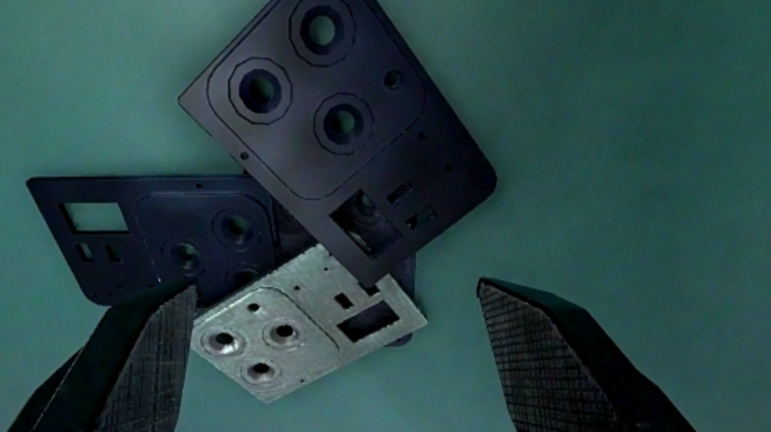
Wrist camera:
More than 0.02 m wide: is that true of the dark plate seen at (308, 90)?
yes
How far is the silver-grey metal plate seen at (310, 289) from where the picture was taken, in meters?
It's 0.145 m away.
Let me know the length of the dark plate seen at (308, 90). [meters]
It's 0.074 m long.
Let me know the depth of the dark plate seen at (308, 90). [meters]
Its depth is about 0.108 m.
